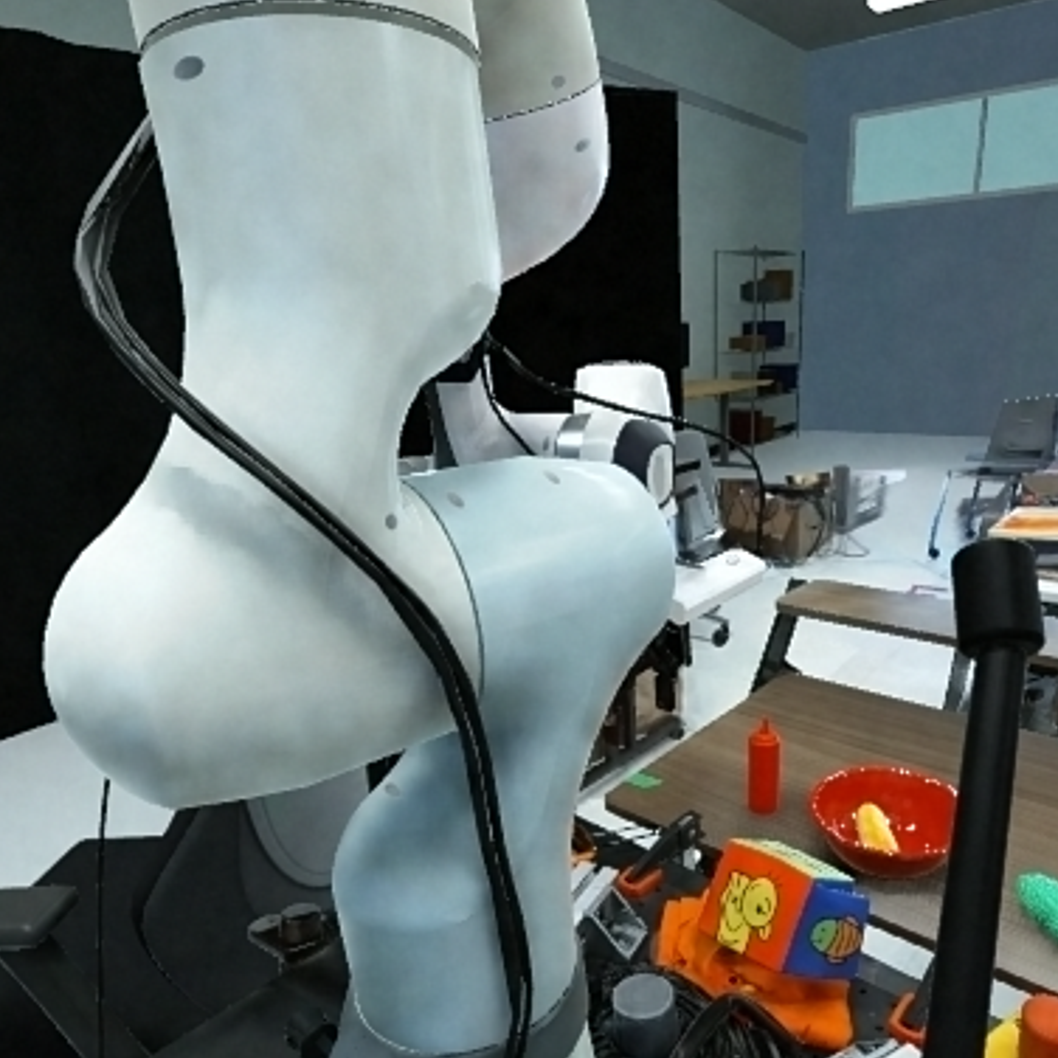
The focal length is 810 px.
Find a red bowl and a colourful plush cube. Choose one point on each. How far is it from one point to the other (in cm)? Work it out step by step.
Red bowl: at (929, 831), depth: about 85.8 cm
Colourful plush cube: at (786, 904), depth: about 58.9 cm
Gap across the image: about 20.1 cm
Depth gap = 85.8 - 58.9 = 26.9 cm
Straight-line distance = sqrt(gap across the image^2 + depth gap^2) = sqrt(20.1^2 + 26.9^2) = 33.6 cm
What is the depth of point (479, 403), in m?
0.611
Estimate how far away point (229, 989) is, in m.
0.850
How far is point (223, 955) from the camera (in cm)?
84.0
